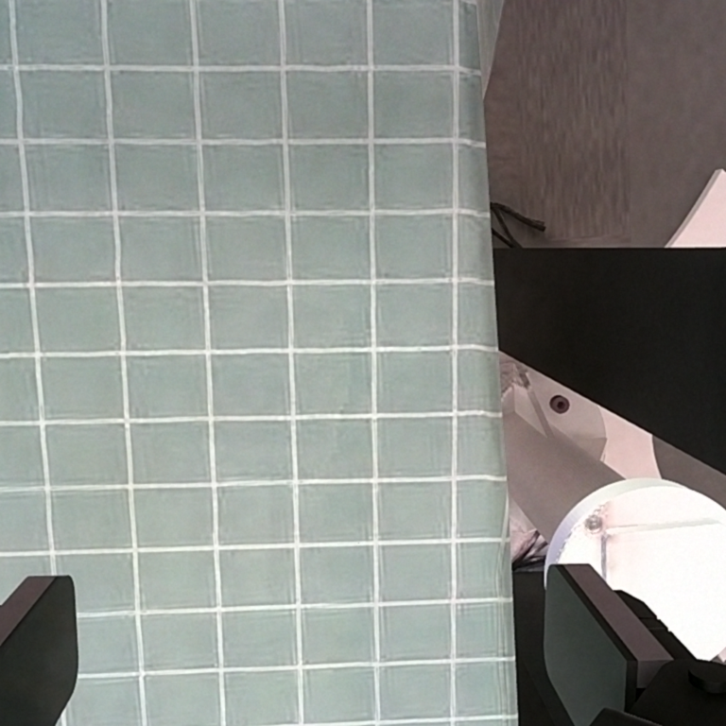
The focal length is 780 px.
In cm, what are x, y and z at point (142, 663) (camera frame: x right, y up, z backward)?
(-13.1, -17.8, -46.0)

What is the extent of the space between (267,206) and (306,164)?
0.102 feet

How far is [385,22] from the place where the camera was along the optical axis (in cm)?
41.6

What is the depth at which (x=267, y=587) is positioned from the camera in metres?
0.46

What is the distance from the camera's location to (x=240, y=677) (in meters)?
0.47

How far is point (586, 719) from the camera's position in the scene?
12.2 centimetres

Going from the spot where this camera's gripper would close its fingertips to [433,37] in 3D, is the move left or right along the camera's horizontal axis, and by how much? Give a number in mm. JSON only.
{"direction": "right", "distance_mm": 47}

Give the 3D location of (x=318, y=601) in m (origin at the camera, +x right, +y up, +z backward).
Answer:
(-0.027, -0.142, -0.462)

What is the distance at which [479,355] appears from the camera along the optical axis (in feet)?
1.46

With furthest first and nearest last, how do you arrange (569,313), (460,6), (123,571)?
1. (569,313)
2. (123,571)
3. (460,6)

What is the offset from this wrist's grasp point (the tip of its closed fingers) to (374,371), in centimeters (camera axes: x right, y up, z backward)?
(1.6, 4.1, -29.6)

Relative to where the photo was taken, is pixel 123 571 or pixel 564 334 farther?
pixel 564 334

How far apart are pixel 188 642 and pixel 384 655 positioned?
0.384 feet

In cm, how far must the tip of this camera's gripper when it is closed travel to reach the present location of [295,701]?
36.1

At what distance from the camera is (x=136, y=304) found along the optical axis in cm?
43.0

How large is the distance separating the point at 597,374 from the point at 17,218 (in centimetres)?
49.4

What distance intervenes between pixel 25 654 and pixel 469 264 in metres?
0.35

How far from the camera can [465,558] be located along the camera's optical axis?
18.24 inches

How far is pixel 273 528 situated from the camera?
453 millimetres

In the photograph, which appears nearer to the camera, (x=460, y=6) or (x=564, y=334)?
(x=460, y=6)

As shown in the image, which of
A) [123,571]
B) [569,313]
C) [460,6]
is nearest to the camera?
[460,6]

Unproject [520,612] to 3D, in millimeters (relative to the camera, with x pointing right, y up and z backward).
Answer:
(219, -346, -1080)

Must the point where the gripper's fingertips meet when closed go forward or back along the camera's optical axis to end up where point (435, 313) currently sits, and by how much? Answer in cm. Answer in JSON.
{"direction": "forward", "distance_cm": 29.3}

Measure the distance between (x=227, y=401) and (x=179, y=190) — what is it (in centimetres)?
11.9

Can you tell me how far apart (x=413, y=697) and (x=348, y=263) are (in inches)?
10.45

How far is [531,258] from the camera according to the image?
91.2cm

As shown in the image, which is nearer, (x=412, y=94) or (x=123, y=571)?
(x=412, y=94)
